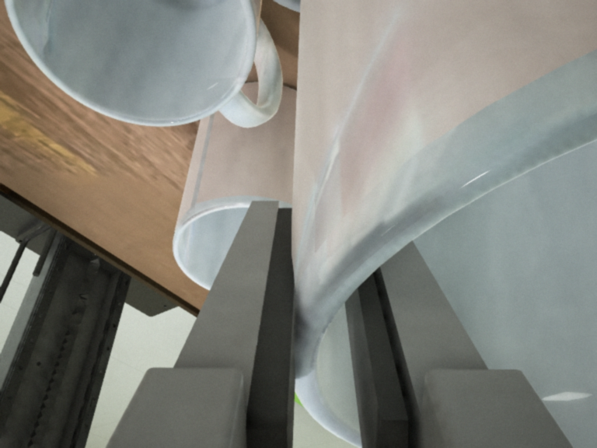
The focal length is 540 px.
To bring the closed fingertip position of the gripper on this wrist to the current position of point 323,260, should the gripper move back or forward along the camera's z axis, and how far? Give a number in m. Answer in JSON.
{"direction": "back", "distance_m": 0.033}

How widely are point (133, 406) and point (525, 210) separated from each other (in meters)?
0.109

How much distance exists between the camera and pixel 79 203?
39.4cm

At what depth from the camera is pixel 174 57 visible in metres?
0.236

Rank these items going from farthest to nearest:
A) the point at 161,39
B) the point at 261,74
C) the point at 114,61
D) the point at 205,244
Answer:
the point at 205,244 > the point at 261,74 > the point at 161,39 > the point at 114,61

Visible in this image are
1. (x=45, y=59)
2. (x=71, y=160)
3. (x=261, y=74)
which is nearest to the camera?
(x=45, y=59)

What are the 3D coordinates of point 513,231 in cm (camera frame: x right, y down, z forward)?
(4.8, 0.2, 11.9)

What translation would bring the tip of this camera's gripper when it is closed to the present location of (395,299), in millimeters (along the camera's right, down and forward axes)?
(6, 4, -29)

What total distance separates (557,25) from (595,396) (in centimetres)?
7.9

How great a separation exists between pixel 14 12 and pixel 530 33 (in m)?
0.184

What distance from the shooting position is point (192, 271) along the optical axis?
0.291 m

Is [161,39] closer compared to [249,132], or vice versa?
[161,39]

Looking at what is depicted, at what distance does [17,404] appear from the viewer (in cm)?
73.0

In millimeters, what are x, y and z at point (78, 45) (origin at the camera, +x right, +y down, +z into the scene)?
(-86, -70, 211)

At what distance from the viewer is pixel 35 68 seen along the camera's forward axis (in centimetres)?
30.6

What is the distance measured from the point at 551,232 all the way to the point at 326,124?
0.077 m

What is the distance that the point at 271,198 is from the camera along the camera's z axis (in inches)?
9.78

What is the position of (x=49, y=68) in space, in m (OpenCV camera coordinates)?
(-0.090, -0.056, 0.193)

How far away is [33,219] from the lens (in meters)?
0.918

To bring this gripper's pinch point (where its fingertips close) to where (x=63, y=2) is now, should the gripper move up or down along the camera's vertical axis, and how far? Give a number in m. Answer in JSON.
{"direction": "up", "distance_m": 0.089}

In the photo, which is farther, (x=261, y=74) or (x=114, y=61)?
(x=261, y=74)

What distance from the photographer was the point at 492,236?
119 millimetres

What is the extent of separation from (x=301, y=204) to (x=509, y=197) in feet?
0.263

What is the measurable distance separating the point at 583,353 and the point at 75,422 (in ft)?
2.636

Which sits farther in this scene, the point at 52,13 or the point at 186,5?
the point at 186,5

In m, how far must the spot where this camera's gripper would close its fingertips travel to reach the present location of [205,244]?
0.234

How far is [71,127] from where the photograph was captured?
1.113ft
